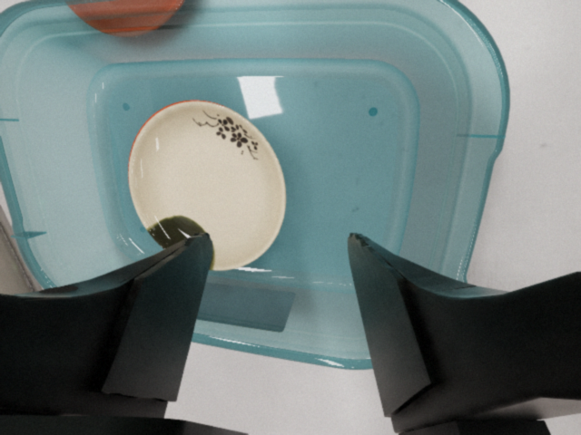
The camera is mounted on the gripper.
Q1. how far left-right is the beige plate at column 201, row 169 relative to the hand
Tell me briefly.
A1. From here, 75 millimetres to the left.

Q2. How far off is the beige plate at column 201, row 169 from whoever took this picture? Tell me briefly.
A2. It's roughly 255 millimetres from the lens.

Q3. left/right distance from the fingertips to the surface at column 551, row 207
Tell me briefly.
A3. 214 millimetres to the right to line up with the surface at column 551, row 207.

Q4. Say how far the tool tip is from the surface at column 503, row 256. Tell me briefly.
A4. The surface at column 503, row 256 is 220 millimetres away.

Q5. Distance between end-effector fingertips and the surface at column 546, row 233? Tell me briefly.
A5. 236 millimetres.

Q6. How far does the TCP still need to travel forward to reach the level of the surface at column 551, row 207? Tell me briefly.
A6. Roughly 69 millimetres.

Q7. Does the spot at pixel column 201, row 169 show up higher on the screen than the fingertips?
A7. Yes.

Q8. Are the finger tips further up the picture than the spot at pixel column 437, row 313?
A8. Yes.

